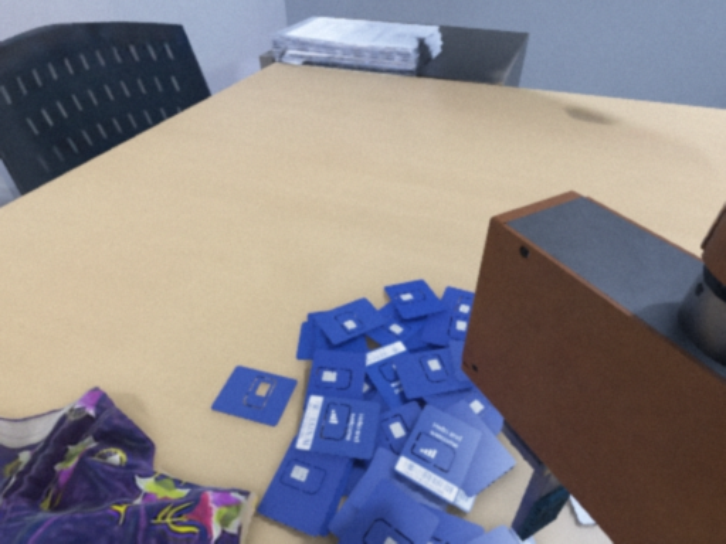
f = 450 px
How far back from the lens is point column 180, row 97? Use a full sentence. The camera's distance to point column 180, row 97 comes out to 1017 mm.
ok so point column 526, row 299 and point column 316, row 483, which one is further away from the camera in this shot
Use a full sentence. From the camera's viewpoint, the farther of point column 526, row 299 and point column 316, row 483 is point column 316, row 483.
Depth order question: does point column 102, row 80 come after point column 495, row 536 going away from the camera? yes
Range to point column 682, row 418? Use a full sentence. The z-distance from the camera to point column 682, row 418 is 120 mm.
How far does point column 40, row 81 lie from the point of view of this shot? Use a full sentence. Point column 40, row 81 is at a depth of 810 mm.
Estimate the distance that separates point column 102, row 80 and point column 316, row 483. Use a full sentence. In the real scene, point column 102, row 80 and point column 316, row 483 are separated by 927 mm, point to point.
